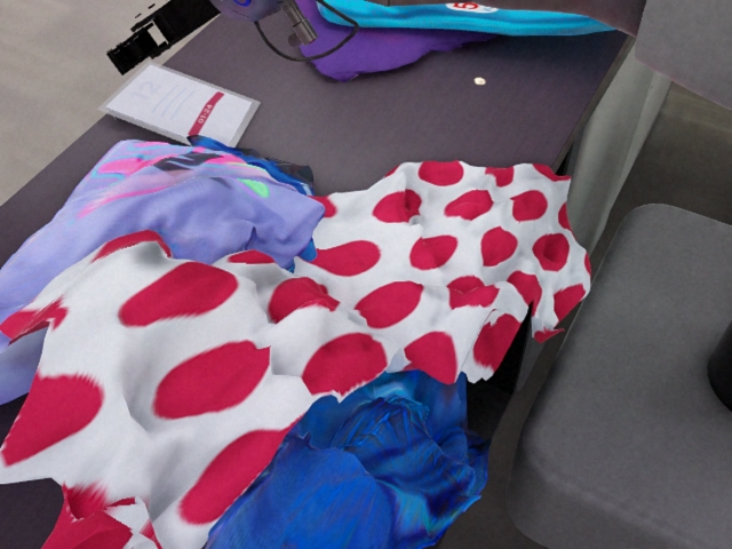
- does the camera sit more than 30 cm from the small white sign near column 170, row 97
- Yes.
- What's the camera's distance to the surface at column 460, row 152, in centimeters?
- 65.0 cm.
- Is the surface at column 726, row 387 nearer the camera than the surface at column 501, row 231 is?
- No.
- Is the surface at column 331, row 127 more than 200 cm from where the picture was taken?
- No.
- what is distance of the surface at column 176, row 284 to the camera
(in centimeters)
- 41.9 cm.
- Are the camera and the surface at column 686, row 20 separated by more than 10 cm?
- Yes.
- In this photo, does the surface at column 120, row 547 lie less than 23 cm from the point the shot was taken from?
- No.
